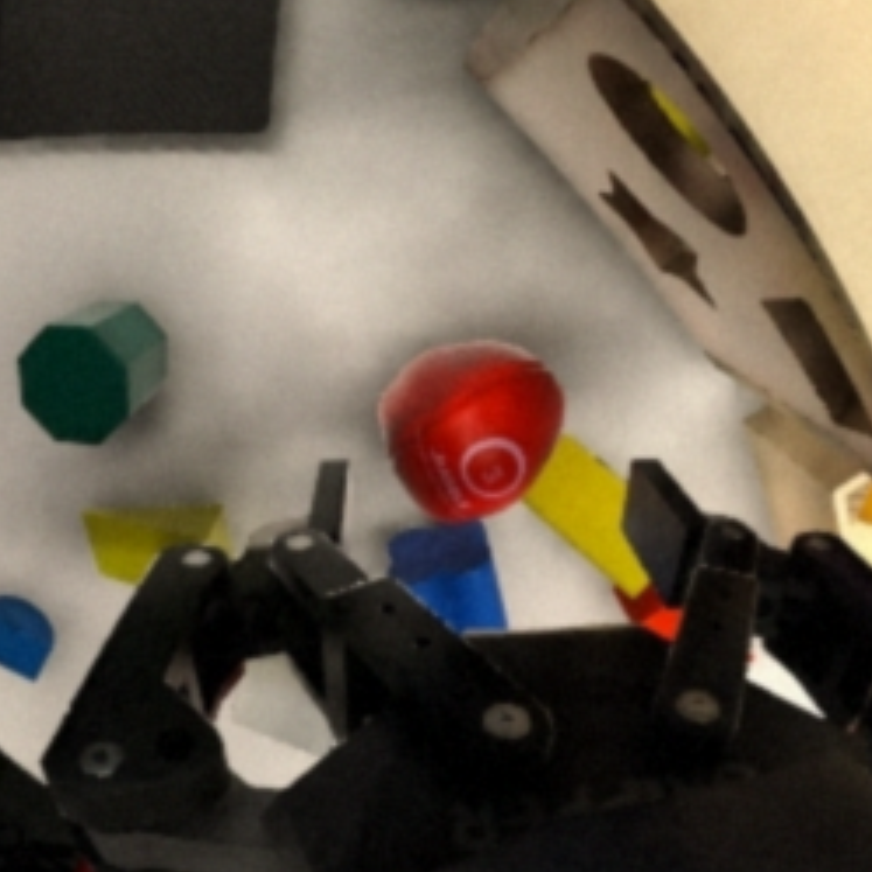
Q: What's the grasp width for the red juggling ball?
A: 5.2 centimeters
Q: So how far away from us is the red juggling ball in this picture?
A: 17.9 centimeters
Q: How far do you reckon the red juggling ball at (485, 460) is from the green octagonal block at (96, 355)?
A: 11.5 centimeters
